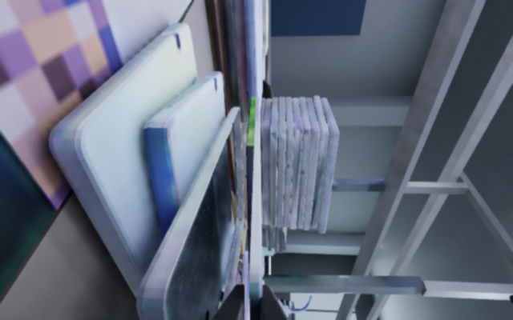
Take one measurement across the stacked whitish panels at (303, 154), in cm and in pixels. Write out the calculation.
Real span ≈ 24.3 cm
Opposite edges: (303, 216), (304, 99)
Apparent span = √((304 − 303)² + (216 − 99)²) = 117 px
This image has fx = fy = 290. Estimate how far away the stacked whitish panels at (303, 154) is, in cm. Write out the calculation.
Depth = focal length × real span ÷ apparent span = 290 × 24.3 ÷ 117 = 60.2 cm
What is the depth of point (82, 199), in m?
0.113
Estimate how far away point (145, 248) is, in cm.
14.8
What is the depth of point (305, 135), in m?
0.504
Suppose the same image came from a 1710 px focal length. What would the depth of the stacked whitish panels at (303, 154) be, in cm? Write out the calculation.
Depth = focal length × real span ÷ apparent span = 1710 × 24.3 ÷ 117 = 355.2 cm
